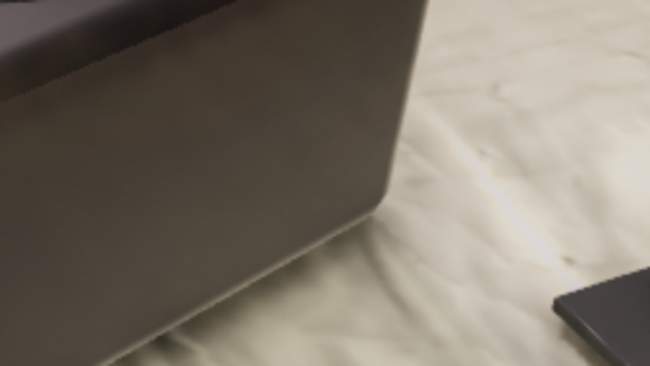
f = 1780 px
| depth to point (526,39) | 315mm |
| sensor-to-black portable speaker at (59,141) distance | 194mm |
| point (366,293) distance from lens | 251mm |
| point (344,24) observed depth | 226mm |
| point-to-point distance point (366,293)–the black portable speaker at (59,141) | 70mm |
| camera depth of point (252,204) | 231mm |
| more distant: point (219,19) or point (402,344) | point (402,344) |
